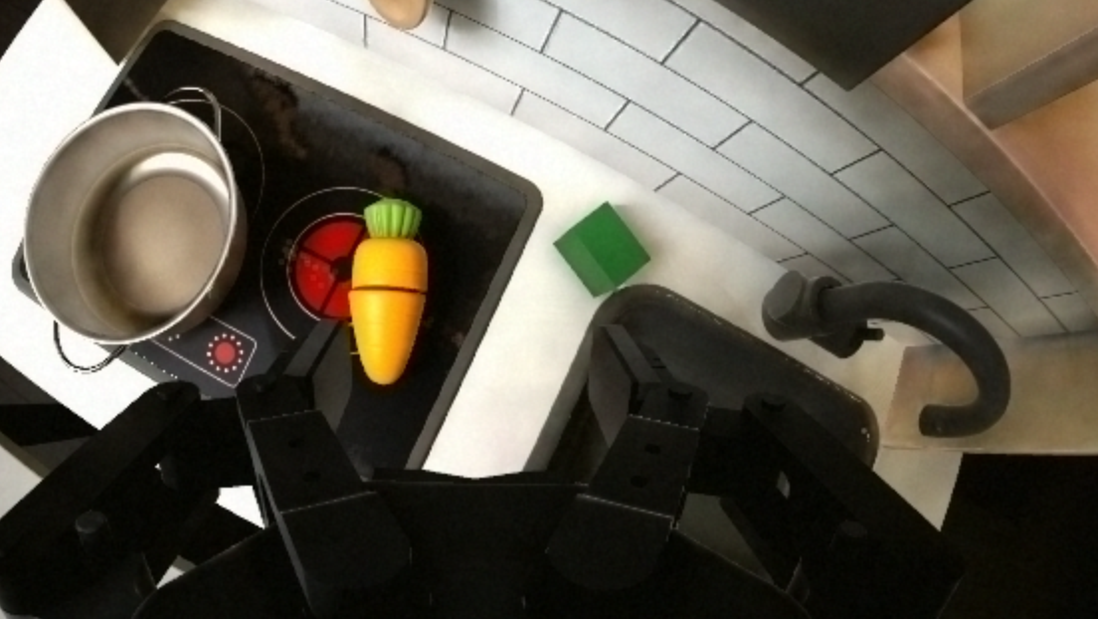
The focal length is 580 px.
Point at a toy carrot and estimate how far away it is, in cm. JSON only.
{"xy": [374, 311], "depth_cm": 26.9}
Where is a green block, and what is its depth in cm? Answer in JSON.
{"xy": [619, 249], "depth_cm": 29.7}
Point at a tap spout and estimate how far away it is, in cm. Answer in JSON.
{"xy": [910, 307], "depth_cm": 23.4}
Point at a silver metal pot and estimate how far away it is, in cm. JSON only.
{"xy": [108, 221], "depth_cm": 28.6}
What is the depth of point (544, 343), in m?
0.32
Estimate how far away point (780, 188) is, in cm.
27.5
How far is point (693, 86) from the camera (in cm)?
23.9
